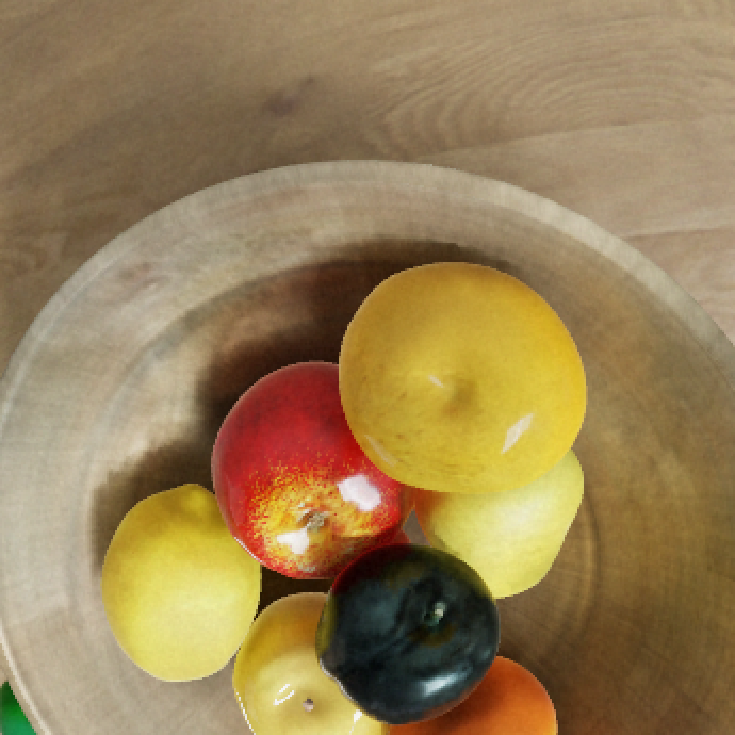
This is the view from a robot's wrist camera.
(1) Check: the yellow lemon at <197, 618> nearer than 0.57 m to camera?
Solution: yes
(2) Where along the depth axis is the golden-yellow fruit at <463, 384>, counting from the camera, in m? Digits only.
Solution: 0.178
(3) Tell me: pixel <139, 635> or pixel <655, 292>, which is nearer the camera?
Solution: pixel <655, 292>
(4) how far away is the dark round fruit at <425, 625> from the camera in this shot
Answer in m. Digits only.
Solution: 0.201
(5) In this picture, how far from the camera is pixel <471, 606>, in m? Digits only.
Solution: 0.206
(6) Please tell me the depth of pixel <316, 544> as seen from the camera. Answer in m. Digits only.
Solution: 0.224
